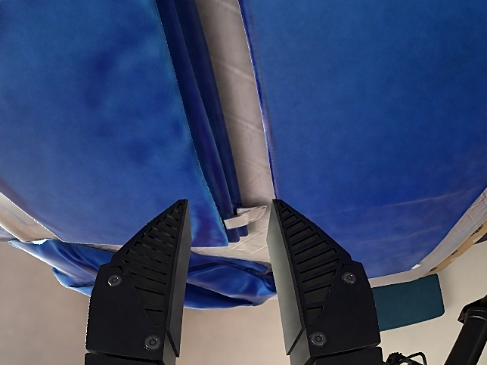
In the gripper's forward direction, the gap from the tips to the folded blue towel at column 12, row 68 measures 2.1 inches.
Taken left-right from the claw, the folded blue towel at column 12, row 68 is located 5.7 inches left.
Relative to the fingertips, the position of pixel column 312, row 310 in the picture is lower.
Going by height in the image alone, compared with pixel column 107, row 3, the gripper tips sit lower.
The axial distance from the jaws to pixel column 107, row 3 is 1.5 inches.
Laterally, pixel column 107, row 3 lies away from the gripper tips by 2.4 inches left.
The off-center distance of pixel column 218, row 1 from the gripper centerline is 0.2 inches left.
